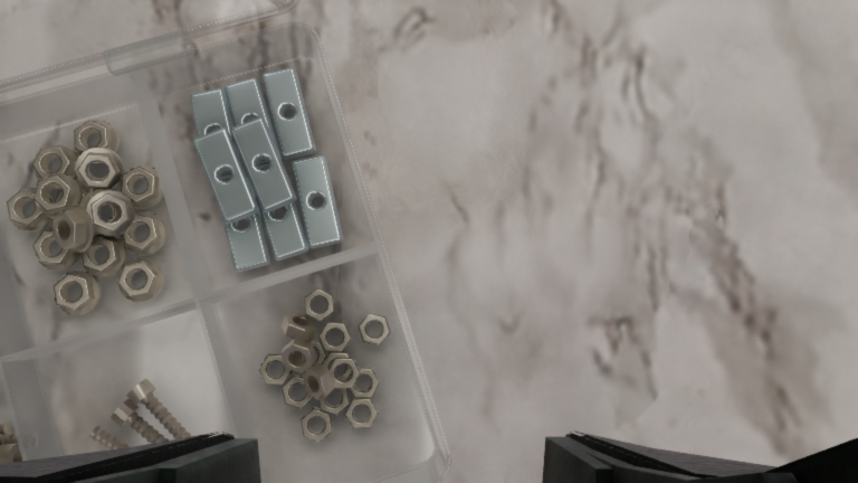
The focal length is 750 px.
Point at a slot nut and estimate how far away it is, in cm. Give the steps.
Pixel: (213, 144)
Edges: (209, 133), (242, 219)
Apparent size = √((242 - 209)² + (219 - 133)²) = 92 px
True size ≈ 2.5 cm
Distance = focal length × true size / apparent size = 750 × 2.5 / 92 = 20.4 cm
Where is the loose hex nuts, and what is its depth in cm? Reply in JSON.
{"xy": [315, 375], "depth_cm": 19.6}
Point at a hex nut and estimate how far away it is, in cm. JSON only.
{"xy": [373, 316], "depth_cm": 20.6}
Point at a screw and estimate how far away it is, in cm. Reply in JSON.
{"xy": [135, 423], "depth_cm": 19.8}
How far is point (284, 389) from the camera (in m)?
0.20
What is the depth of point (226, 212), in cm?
20.2
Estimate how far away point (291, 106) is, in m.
0.21
